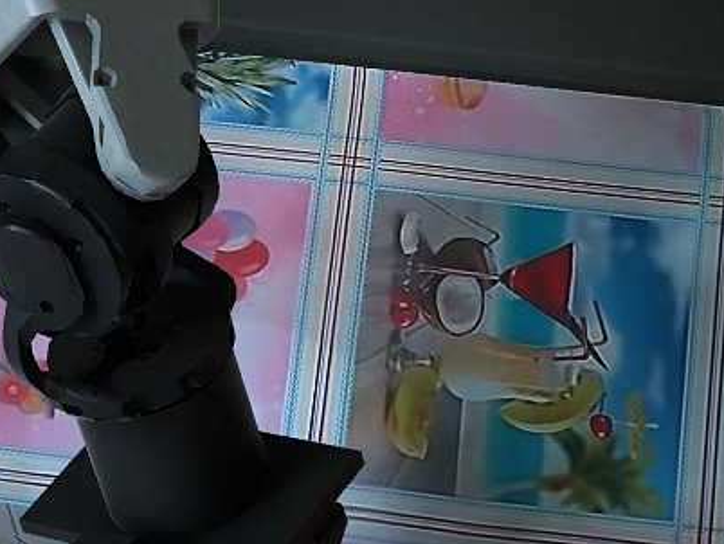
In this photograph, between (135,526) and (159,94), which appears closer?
(159,94)

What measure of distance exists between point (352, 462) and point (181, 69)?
15.8cm

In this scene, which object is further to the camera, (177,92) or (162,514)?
(162,514)

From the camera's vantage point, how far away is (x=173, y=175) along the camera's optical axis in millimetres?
902

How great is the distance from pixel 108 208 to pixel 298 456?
5.70 inches

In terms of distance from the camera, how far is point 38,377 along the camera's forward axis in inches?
37.06

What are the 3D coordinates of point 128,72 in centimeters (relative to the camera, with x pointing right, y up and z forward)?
(-7.2, 6.1, 90.9)

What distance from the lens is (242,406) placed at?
0.978 m

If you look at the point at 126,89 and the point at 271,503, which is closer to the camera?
the point at 126,89

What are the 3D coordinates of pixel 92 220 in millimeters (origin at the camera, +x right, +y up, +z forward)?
(-82, 16, 898)

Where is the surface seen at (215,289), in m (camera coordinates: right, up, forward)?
(-0.049, -0.006, 0.978)

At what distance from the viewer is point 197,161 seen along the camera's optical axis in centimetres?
91.0

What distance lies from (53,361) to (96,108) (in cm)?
10.5

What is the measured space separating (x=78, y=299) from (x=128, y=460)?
74 mm

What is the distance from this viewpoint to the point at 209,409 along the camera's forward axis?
962 mm

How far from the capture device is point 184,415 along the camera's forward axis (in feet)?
3.139

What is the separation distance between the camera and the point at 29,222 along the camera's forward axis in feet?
2.972

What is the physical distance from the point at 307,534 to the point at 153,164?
150 mm

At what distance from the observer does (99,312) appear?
0.922 m

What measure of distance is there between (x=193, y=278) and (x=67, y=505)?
9.5cm

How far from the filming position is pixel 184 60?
3.026 feet
